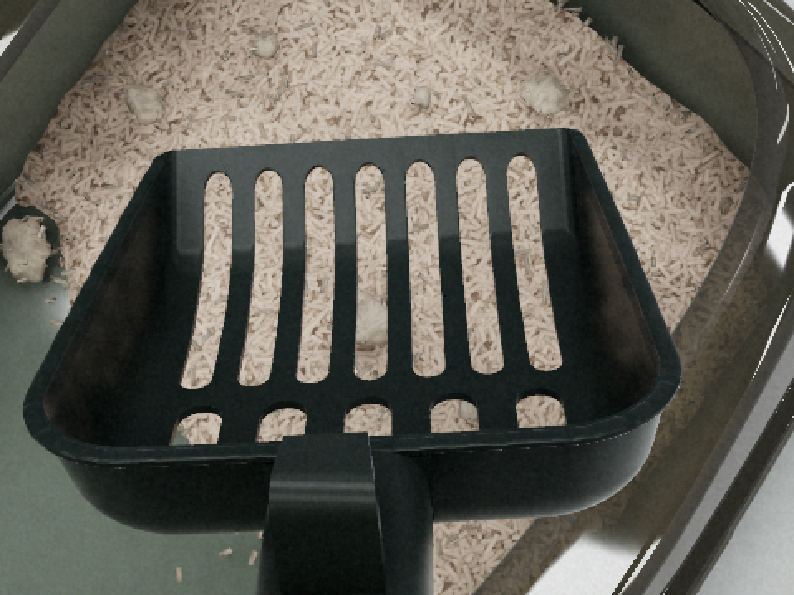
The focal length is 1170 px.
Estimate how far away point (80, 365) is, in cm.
20.2
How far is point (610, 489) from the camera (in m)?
0.186
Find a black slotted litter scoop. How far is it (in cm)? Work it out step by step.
Location: (103, 377)
Edges: (169, 535), (642, 269)
Size in pixels = √((642 − 169)² + (535 − 269)²) = 543 px
Physical size ≈ 9.2 cm
Depth = focal length × physical size ÷ size in pixels = 1170 × 9.2 ÷ 543 = 19.8 cm
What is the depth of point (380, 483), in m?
0.162
